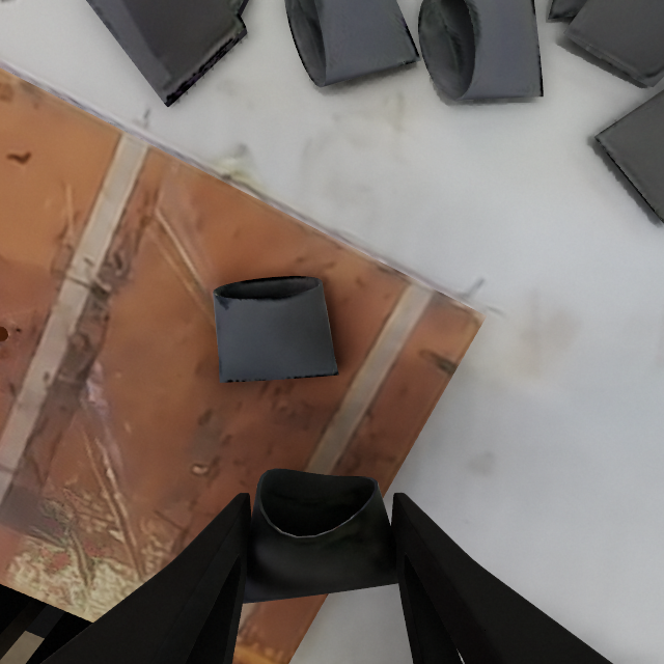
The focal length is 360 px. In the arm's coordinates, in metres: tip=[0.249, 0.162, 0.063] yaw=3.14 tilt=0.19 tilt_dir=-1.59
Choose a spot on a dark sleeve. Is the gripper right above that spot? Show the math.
Dark sleeve: at (289, 340)
Where the gripper would land: (320, 453)
Gap right in the picture: about -0.010 m
Gap up in the picture: about 0.046 m
Picture right, in the arm's axes = (cos(yaw), sin(yaw)) = (cos(3.14), sin(3.14)) = (-1.000, 0.002)
Picture up, in the arm's axes = (-sin(yaw), cos(yaw)) = (-0.002, -1.000)
Move = gap right * picture right + gap up * picture up = -0.010 * (-1.000, 0.002) + 0.046 * (-0.002, -1.000) = (0.010, -0.046) m
New position = tip + move = (0.249, 0.162) + (0.010, -0.046) = (0.259, 0.116) m
Distance to move = sqrt(0.010^2 + (-0.046)^2) = 0.047 m
Lined up (within 0.02 m)? 0.047 >= 0.02, so no
